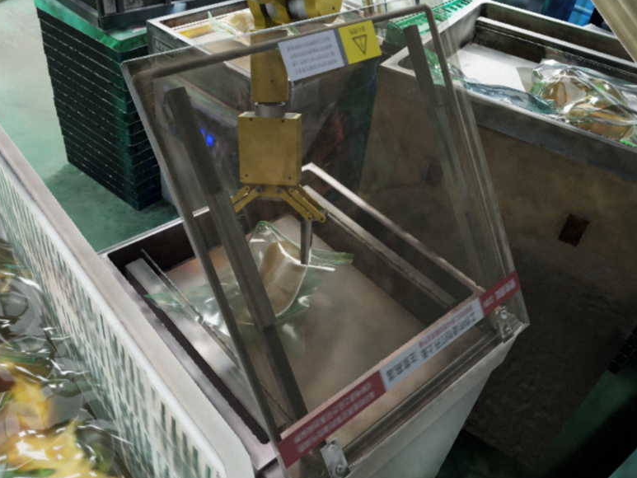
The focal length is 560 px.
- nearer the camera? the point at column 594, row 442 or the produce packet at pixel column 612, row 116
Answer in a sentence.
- The produce packet at pixel column 612, row 116 is closer to the camera.
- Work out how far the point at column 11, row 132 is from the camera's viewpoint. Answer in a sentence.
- The depth is 2129 millimetres.
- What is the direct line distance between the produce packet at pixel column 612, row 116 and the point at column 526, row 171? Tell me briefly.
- Somewhere around 155 millimetres.
